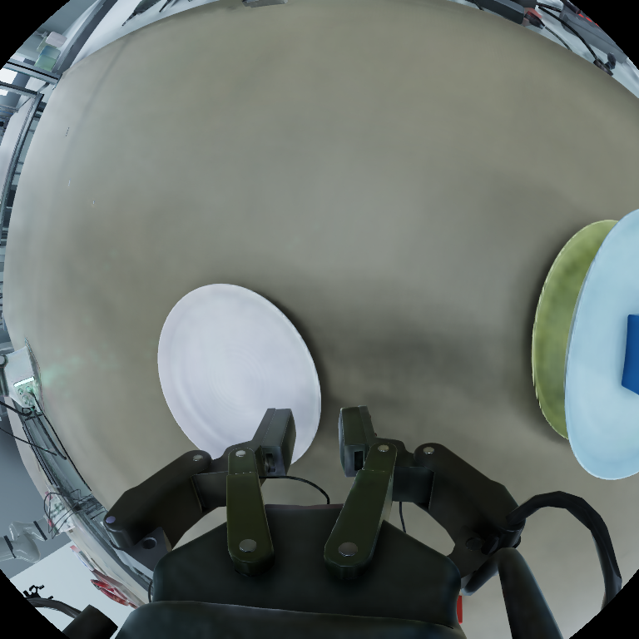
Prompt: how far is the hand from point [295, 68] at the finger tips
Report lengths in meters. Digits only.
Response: 0.328

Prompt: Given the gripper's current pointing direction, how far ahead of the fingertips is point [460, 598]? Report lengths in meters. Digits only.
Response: 0.016

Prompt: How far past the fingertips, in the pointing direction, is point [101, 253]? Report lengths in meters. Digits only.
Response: 0.162

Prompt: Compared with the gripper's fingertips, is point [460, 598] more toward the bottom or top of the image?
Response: bottom

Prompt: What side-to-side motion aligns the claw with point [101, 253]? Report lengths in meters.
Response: left 0.334

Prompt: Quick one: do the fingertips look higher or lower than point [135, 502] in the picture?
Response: higher

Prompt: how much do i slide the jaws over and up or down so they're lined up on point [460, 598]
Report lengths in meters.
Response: right 0.191, down 0.314

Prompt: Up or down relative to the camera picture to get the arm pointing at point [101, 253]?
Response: up

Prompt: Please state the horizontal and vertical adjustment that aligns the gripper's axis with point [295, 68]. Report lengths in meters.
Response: left 0.025, up 0.320

